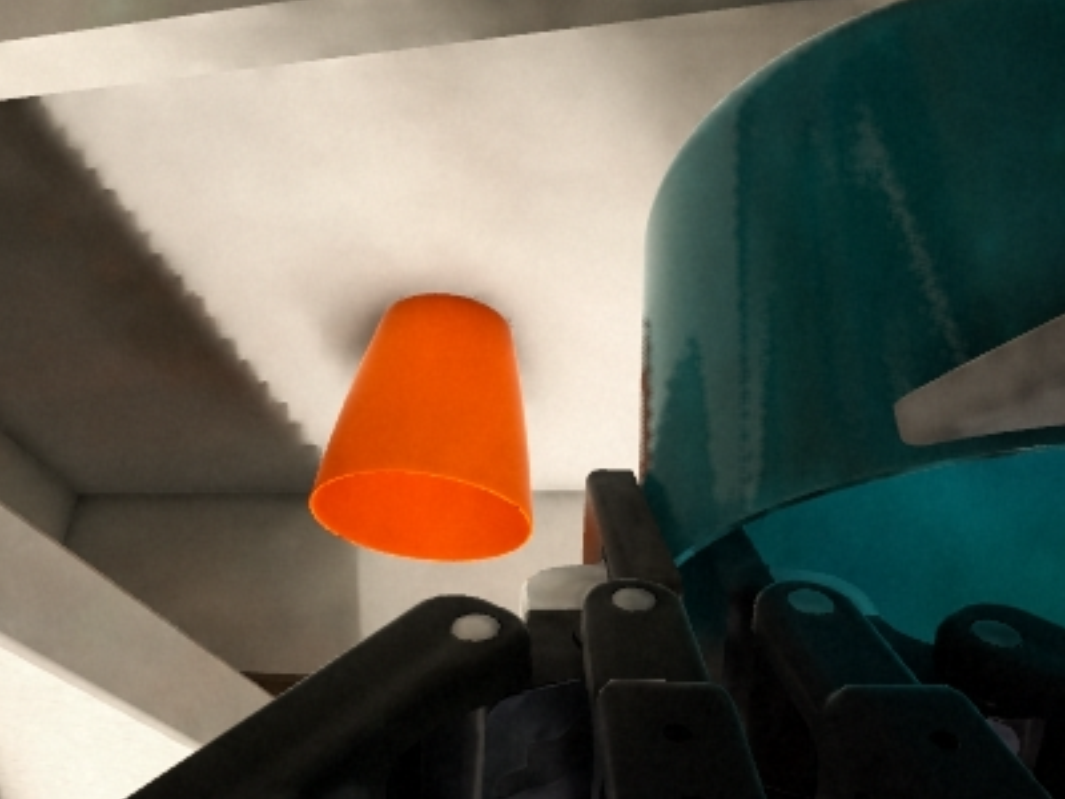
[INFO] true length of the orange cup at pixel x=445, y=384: 0.100 m.
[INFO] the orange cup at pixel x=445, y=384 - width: 0.067 m.
